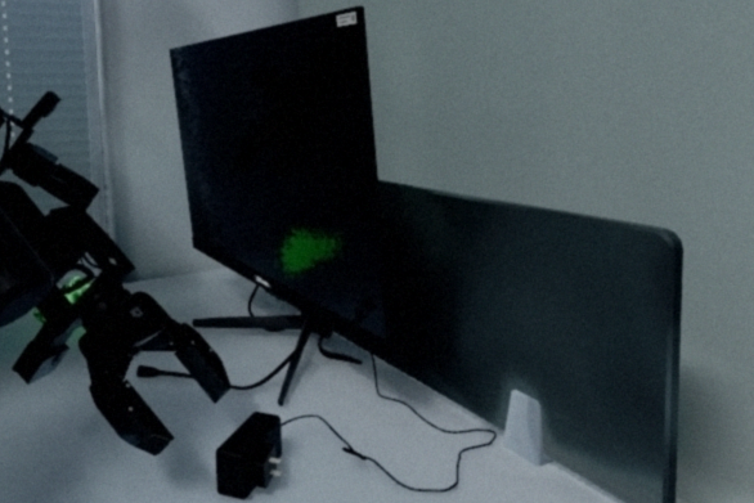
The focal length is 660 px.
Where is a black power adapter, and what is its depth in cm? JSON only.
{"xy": [241, 465], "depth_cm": 62.7}
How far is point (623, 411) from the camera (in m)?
0.593
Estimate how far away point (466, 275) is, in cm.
76.4
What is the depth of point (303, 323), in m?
1.029
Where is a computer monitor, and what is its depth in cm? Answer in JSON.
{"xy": [291, 93], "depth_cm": 81.4}
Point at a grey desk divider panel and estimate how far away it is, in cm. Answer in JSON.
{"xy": [499, 306], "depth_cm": 72.0}
